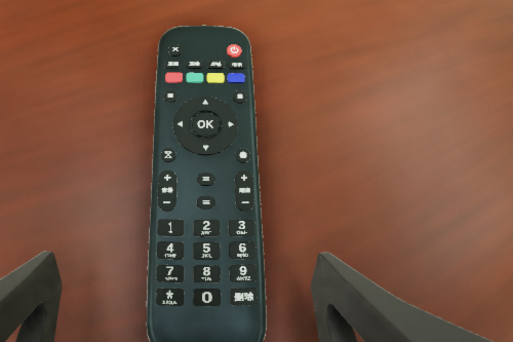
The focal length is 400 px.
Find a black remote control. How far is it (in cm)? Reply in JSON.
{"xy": [192, 81], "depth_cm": 16.8}
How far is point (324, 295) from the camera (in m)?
0.10
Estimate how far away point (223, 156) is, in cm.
15.4
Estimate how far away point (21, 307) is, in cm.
7.6
